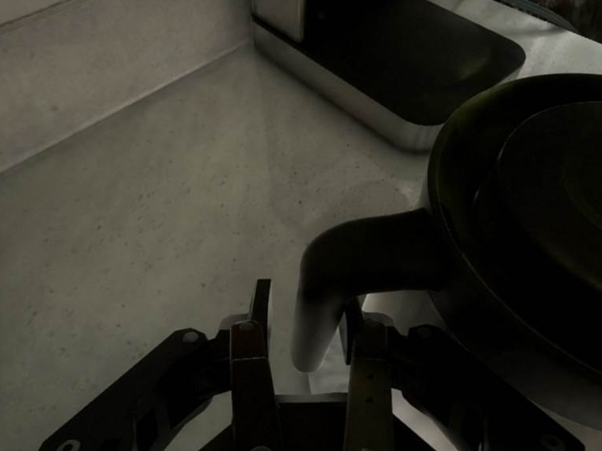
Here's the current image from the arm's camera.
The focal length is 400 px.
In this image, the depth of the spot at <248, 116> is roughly 41.0 centimeters.
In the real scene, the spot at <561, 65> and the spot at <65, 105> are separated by 52.5 centimeters, point to point.
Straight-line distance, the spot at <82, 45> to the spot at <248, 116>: 15.7 centimeters.
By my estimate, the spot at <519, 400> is 11.2 centimeters from the camera.
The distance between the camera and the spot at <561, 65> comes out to 45.5 centimeters.
